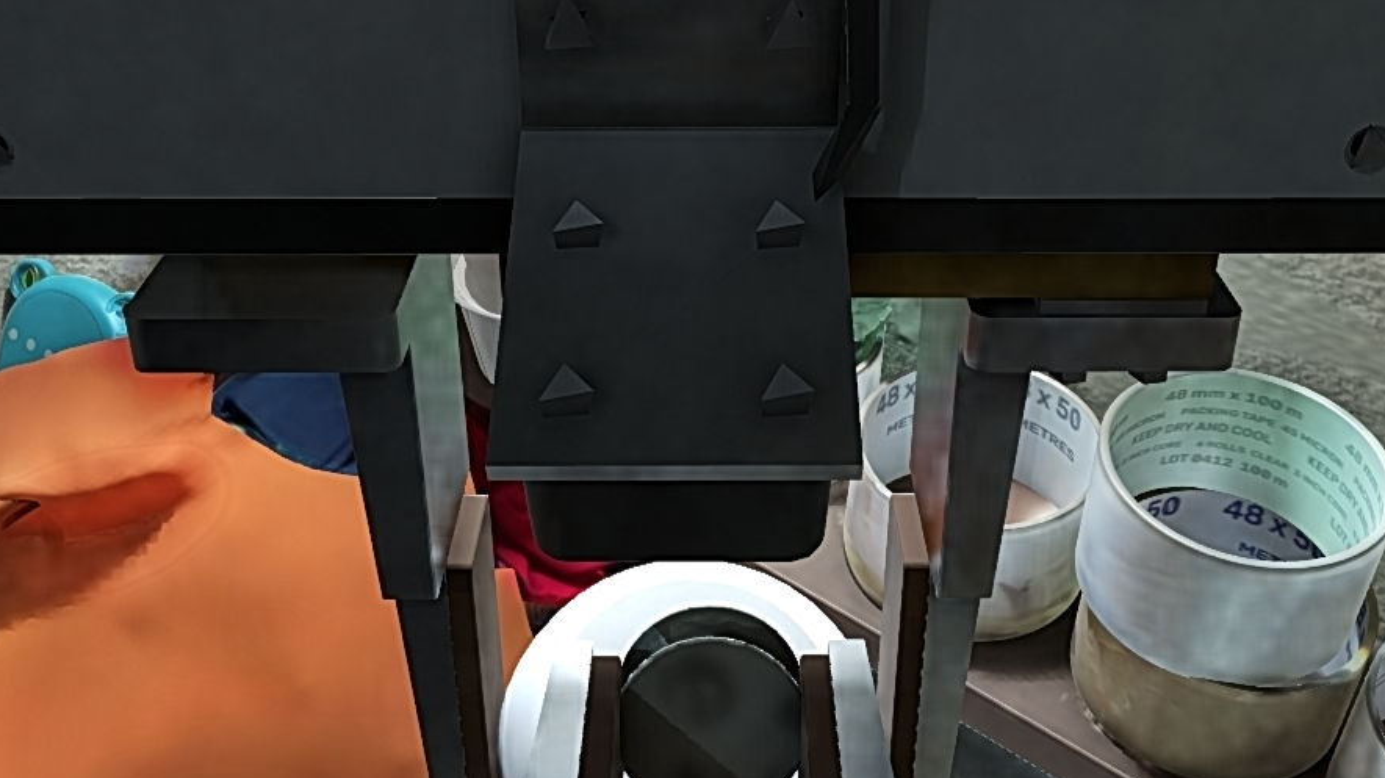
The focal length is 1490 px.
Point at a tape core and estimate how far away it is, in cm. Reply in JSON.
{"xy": [1190, 617], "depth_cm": 40.2}
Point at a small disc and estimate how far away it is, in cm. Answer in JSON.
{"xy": [676, 691], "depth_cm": 15.2}
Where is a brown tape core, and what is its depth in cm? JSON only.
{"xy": [1160, 698], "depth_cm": 42.6}
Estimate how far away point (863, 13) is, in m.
0.117
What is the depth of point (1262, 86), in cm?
12.9
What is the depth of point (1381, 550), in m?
0.398
